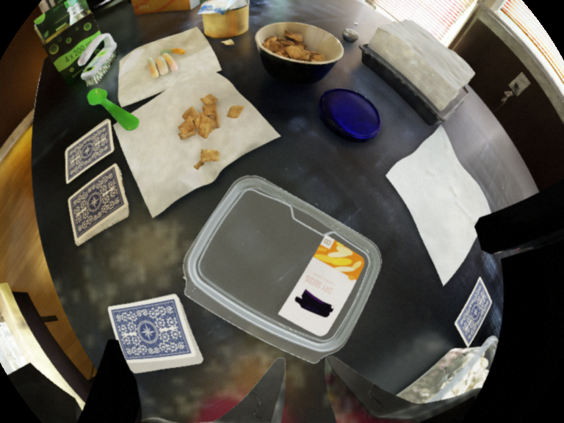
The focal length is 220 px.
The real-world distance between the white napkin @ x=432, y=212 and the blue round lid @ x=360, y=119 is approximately 15.3 cm.
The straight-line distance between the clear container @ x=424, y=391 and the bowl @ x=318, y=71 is 38.2 cm.
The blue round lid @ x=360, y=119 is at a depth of 25.6 cm.
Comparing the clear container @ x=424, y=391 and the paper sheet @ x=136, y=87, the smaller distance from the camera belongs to the clear container.
